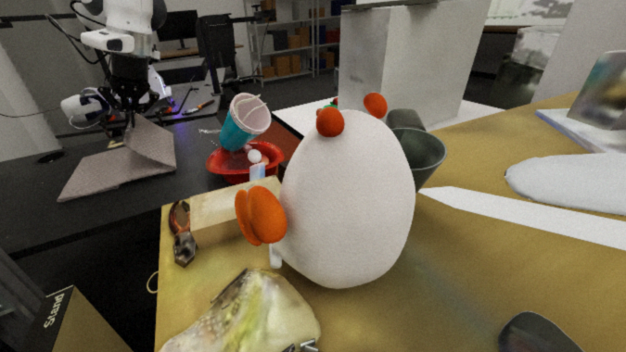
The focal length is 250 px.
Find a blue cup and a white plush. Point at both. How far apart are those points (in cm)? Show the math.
Blue cup: pixel (242, 109), depth ≈ 57.8 cm
White plush: pixel (338, 187), depth ≈ 24.2 cm
Difference in the image plane ≈ 19.8 cm
Depth difference = 57.8 - 24.2 = 33.6 cm
Straight-line distance = sqrt(difference in the image plane^2 + depth difference^2) = sqrt(19.8^2 + 33.6^2) = 39.0 cm
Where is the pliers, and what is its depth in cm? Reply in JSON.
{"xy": [185, 255], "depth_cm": 36.6}
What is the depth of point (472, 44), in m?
0.845
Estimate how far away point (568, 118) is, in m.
0.631
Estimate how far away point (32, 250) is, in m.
0.458
